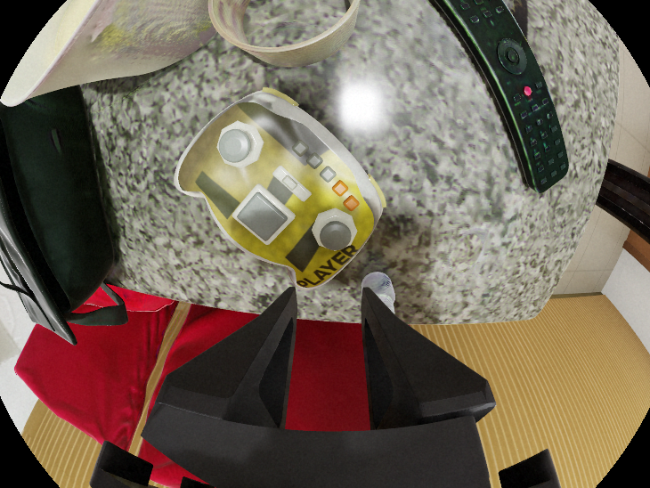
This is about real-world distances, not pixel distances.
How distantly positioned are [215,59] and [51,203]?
184mm

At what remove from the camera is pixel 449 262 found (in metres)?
0.21

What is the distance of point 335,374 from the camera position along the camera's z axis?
29.0 cm

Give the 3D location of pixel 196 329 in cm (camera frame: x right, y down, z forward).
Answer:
(-19.6, 12.9, 32.7)

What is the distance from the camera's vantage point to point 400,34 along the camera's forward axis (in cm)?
12.1

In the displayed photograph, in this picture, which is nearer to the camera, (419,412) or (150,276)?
(419,412)

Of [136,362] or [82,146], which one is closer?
[82,146]

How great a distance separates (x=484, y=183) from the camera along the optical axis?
0.563ft

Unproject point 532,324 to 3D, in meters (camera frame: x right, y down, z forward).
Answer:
(1.090, 0.420, 0.935)

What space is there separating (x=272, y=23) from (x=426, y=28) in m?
0.11

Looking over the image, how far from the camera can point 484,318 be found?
0.25 meters

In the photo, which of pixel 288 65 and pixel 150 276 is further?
pixel 150 276

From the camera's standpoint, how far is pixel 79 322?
6.95 inches

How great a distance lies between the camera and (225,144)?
0.389 feet

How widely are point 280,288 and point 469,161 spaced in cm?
20.5

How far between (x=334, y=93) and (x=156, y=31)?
0.400 feet

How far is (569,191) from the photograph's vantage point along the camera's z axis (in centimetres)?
16.1
